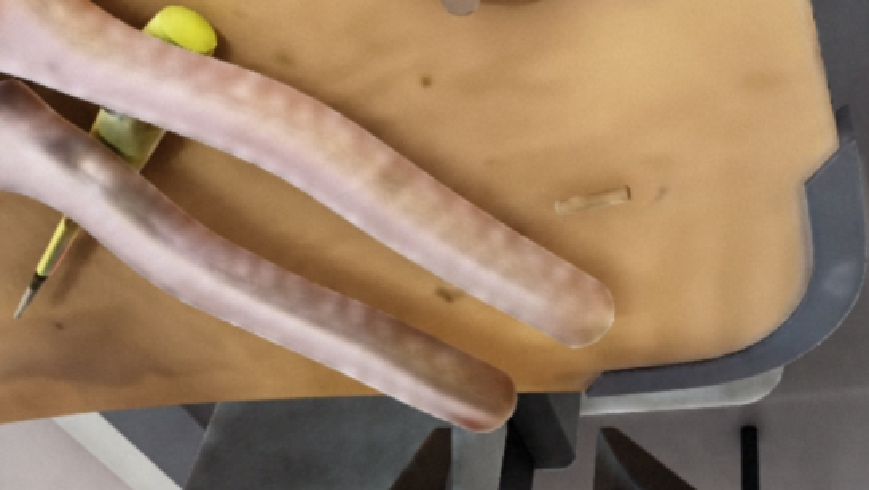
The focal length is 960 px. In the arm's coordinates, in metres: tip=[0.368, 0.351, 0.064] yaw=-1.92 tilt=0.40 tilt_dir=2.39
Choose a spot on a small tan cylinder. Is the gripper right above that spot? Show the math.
Small tan cylinder: pixel (582, 205)
Going straight down, the gripper lands at: (561, 174)
Gap right in the picture ≈ 0.006 m
Gap up in the picture ≈ -0.005 m
Picture right, in the arm's axes = (cos(yaw), sin(yaw)) = (cos(-1.92), sin(-1.92)) = (-0.342, -0.940)
Picture up, in the arm's axes = (-sin(yaw), cos(yaw)) = (0.940, -0.342)
Move = gap right × picture right + gap up × picture up = 0.006 × (-0.342, -0.940) + (-0.005) × (0.940, -0.342) = (-0.007, -0.004) m
Goal = tip + move = (0.368, 0.351) + (-0.007, -0.004) = (0.361, 0.347) m
Length of the move = √((-0.007)² + (-0.004)²) = 0.008 m
Lined up (within 0.02 m)? 0.008 < 0.02, so yes
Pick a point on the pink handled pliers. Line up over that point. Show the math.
Pink handled pliers: pixel (147, 80)
Going straight down, the gripper lands at: (561, 174)
Gap right in the picture ≈ -0.074 m
Gap up in the picture ≈ 0.034 m
Picture right, in the arm's axes = (cos(yaw), sin(yaw)) = (cos(-1.92), sin(-1.92)) = (-0.342, -0.940)
Picture up, in the arm's axes = (-sin(yaw), cos(yaw)) = (0.940, -0.342)
Move = gap right × picture right + gap up × picture up = -0.074 × (-0.342, -0.940) + 0.034 × (0.940, -0.342) = (0.057, 0.058) m
Goal = tip + move = (0.368, 0.351) + (0.057, 0.058) = (0.425, 0.409) m
Length of the move = √(0.057² + 0.058²) = 0.081 m
Already lined up (within 0.02 m)? 0.081 ≥ 0.02, so no
